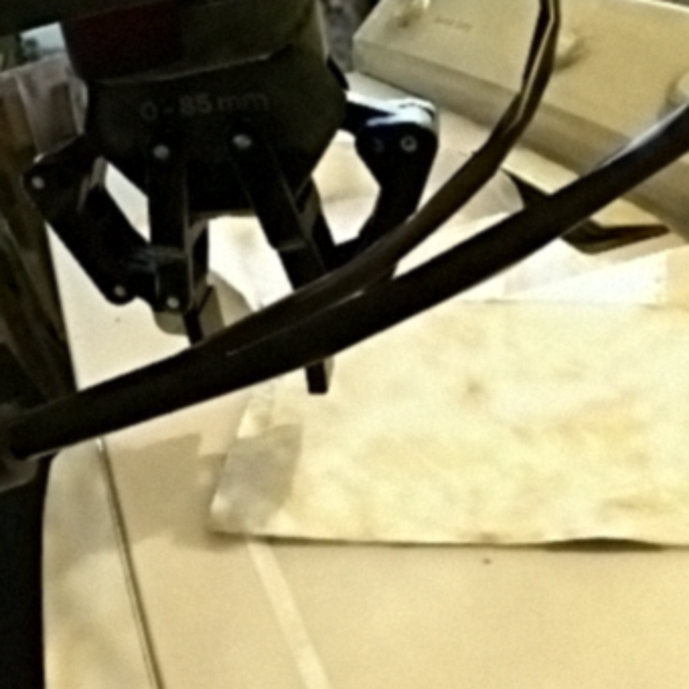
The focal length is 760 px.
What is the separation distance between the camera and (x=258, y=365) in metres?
0.075

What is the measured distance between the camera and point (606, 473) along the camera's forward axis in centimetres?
26.6

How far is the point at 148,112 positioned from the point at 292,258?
6.4cm

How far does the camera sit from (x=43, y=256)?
1.164 m

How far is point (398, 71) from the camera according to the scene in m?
1.022

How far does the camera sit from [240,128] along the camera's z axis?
0.212 metres

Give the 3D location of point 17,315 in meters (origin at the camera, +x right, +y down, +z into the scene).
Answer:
(-0.575, -0.062, 1.265)

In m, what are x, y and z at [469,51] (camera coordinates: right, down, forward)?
(0.157, -0.359, 0.885)

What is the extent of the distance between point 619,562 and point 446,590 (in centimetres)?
6.0

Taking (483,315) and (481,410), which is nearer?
(481,410)

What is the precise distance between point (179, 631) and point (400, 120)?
0.560ft

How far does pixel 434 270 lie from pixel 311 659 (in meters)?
0.178

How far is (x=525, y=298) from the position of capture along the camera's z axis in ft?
1.213

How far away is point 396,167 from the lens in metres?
0.218

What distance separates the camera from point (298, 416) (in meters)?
0.306
